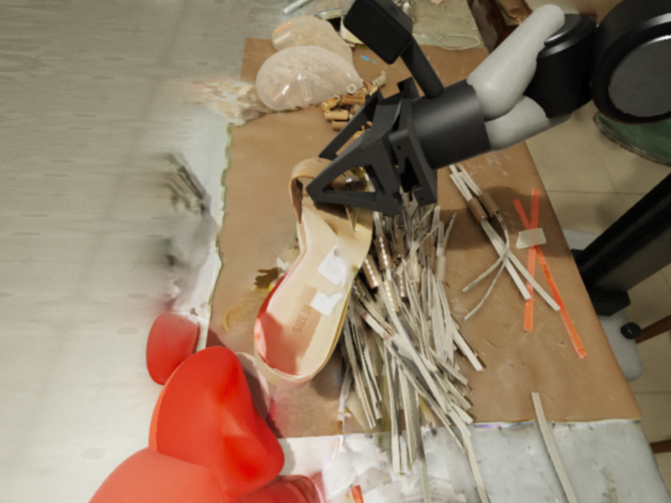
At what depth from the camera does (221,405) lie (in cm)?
32.5

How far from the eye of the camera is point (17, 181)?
0.511 metres

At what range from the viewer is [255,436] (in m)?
0.325

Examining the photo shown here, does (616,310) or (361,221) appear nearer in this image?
(361,221)

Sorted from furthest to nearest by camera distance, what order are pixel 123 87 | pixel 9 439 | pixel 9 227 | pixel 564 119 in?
1. pixel 123 87
2. pixel 9 227
3. pixel 9 439
4. pixel 564 119

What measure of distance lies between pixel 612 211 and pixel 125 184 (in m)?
1.708

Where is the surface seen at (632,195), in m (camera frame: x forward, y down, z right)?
(1.563, -0.230, 1.230)

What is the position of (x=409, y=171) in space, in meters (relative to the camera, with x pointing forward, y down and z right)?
(0.302, -0.063, 0.059)

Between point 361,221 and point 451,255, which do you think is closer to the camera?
point 361,221

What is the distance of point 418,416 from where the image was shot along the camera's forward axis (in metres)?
0.364

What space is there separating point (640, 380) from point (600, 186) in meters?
0.816

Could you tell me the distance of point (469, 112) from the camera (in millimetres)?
260

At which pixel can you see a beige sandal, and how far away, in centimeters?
[342, 237], 33.3 centimeters

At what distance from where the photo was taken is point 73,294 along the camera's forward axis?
432mm

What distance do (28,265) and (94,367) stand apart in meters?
0.160

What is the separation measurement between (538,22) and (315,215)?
0.696 ft

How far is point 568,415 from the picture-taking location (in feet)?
1.275

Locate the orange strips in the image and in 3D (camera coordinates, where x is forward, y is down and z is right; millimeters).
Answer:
[566, 320], at (448, 81, 274)

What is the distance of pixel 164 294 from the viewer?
17.23 inches
